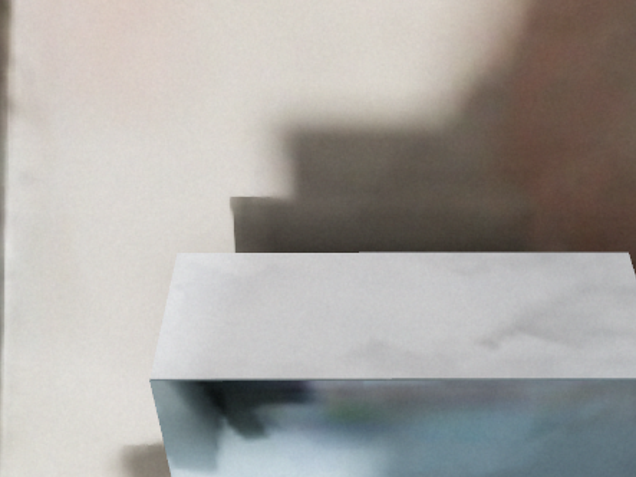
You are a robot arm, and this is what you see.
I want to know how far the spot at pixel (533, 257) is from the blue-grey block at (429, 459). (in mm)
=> 25
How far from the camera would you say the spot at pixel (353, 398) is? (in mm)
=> 95
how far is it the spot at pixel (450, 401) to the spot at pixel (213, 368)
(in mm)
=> 24
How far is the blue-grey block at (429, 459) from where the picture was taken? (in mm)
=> 101
